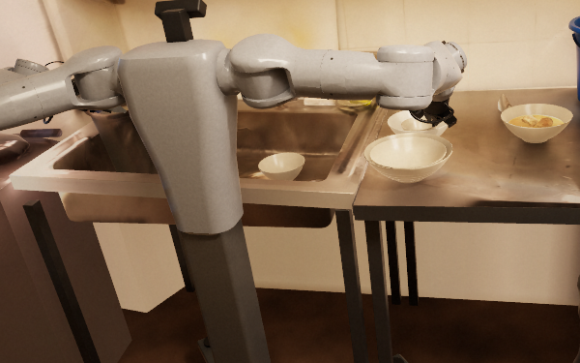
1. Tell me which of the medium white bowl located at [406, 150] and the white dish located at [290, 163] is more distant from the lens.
Comparing the medium white bowl located at [406, 150] with the white dish located at [290, 163], the object at greater depth is the white dish.
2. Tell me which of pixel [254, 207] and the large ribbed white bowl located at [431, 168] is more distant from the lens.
Comparing pixel [254, 207] with the large ribbed white bowl located at [431, 168], the object at greater depth is pixel [254, 207].
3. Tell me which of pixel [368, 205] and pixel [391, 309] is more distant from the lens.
Comparing pixel [368, 205] with pixel [391, 309], the object at greater depth is pixel [391, 309].
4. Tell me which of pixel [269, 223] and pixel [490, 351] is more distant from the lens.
Comparing pixel [269, 223] with pixel [490, 351], the object at greater depth is pixel [490, 351].
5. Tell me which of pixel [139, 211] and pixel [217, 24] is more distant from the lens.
Comparing pixel [139, 211] with pixel [217, 24], the object at greater depth is pixel [217, 24].
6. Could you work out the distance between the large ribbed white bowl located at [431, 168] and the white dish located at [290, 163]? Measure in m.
The 3D distance between the large ribbed white bowl located at [431, 168] and the white dish located at [290, 163] comes to 0.65 meters.
